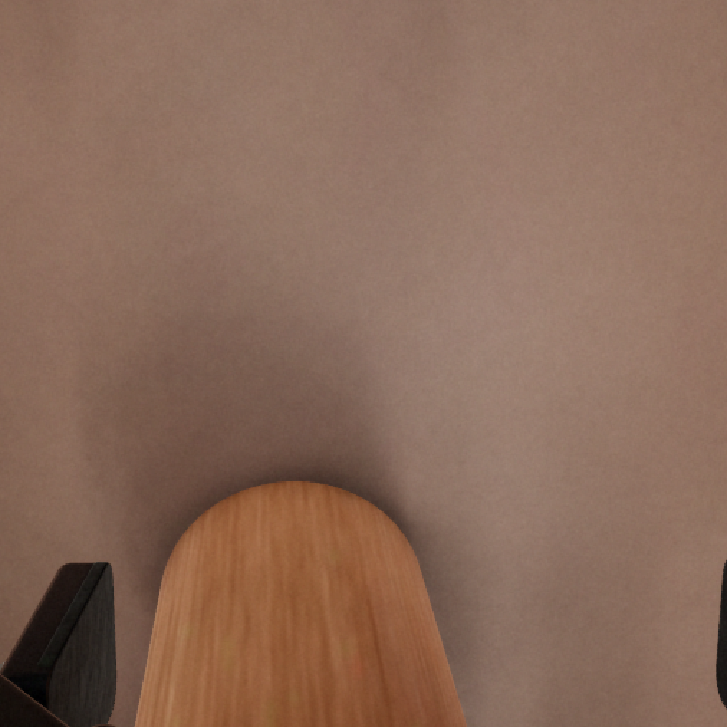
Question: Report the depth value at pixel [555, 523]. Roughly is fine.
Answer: About 13 inches.

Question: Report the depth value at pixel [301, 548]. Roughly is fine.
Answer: About 11 inches.

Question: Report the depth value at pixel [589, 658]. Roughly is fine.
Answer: About 14 inches.

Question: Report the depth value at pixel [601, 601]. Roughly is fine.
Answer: About 14 inches.

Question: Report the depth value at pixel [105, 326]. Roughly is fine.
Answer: About 12 inches.

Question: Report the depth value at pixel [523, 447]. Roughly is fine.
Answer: About 13 inches.

